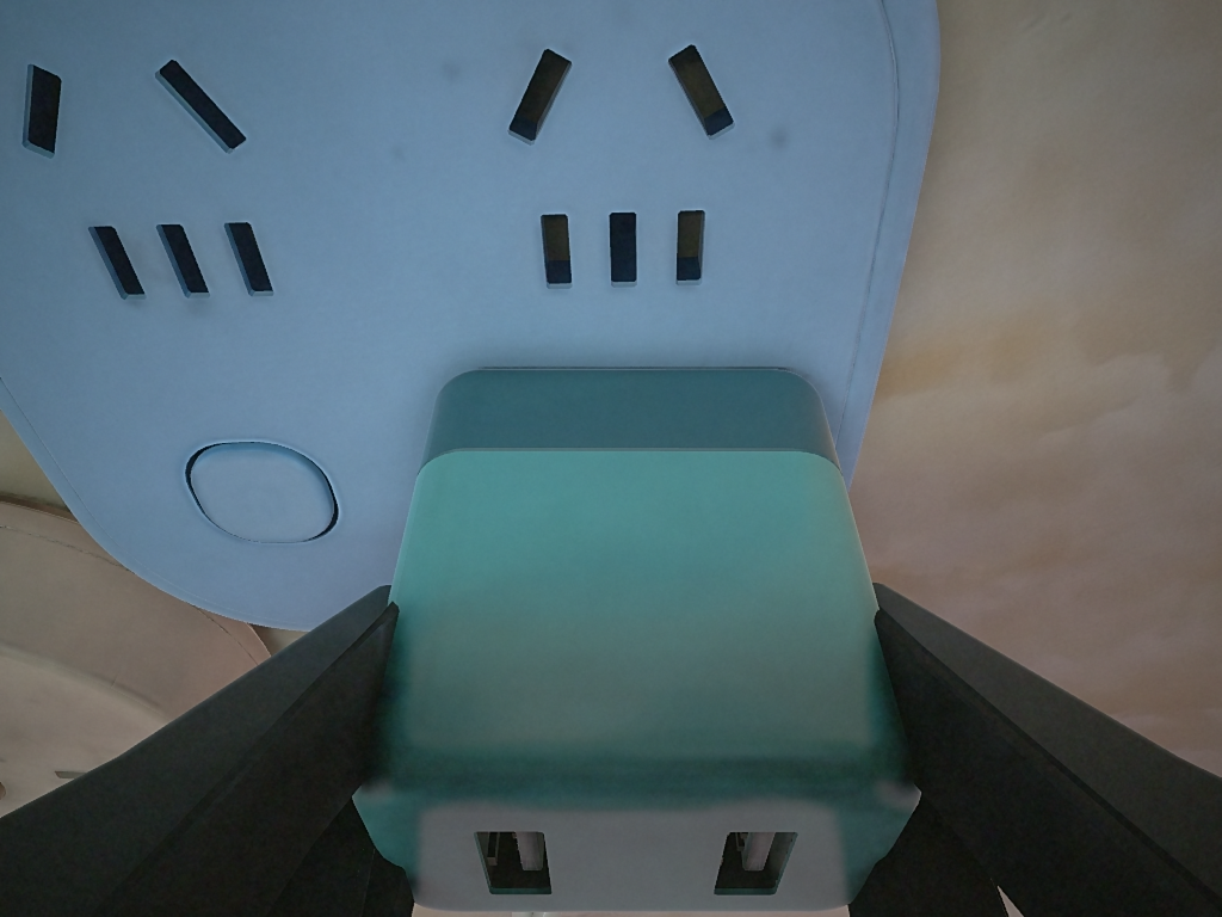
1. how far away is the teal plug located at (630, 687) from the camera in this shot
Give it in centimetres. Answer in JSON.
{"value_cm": 6.0}
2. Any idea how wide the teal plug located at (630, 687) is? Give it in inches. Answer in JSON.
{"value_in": 1.4}
